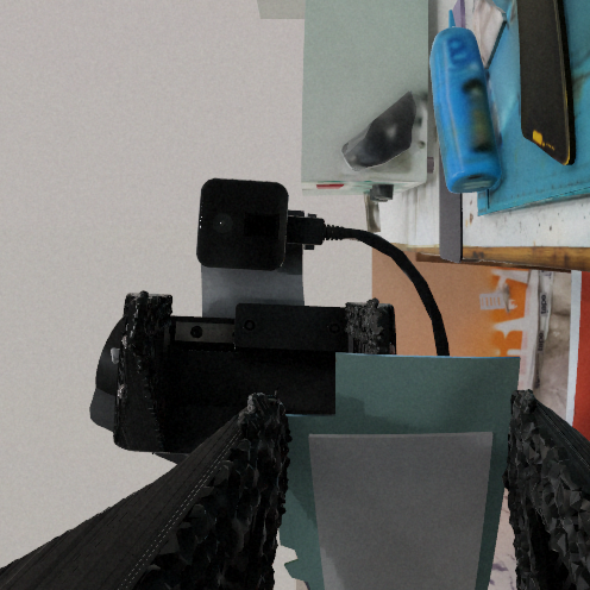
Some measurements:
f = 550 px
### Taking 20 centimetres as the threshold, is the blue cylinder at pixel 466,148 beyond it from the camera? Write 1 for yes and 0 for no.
1

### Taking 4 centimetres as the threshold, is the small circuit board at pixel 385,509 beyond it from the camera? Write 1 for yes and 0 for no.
1

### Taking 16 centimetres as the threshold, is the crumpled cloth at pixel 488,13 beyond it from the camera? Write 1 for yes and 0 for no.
1

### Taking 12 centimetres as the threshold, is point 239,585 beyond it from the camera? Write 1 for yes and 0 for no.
0

